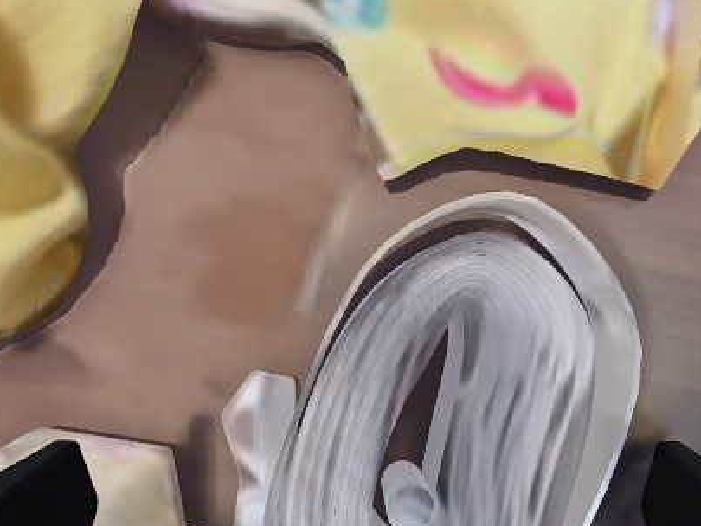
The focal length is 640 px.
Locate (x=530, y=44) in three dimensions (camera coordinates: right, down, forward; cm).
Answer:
(3.6, -4.3, 12.5)

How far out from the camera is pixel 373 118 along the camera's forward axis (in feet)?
0.459

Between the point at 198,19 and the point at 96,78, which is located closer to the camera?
the point at 96,78

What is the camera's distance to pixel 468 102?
12.5 cm

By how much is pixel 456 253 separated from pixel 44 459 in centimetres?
8.3

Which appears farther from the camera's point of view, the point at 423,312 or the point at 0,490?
the point at 423,312

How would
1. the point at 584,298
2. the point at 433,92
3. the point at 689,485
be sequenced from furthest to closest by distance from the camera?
the point at 584,298, the point at 433,92, the point at 689,485

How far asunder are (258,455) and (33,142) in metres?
0.082

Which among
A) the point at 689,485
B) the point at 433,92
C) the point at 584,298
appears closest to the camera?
the point at 689,485

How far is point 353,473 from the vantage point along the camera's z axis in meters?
0.135

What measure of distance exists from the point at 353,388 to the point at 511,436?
36mm

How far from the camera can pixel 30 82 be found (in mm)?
122

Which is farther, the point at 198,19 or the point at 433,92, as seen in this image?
the point at 198,19

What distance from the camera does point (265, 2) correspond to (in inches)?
5.91

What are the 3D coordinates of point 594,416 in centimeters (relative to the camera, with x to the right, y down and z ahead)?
(5.8, 3.6, 14.5)

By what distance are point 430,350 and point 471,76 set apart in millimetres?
55

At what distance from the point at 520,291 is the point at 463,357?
0.019 metres

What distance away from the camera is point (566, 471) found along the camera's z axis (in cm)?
13.3

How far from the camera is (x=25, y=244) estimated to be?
0.136 metres

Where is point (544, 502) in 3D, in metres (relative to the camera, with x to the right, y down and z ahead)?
(0.042, 0.052, 0.133)

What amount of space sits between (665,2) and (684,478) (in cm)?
11.0

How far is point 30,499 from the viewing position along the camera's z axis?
8.4cm

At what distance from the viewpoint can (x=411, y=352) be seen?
13.4cm
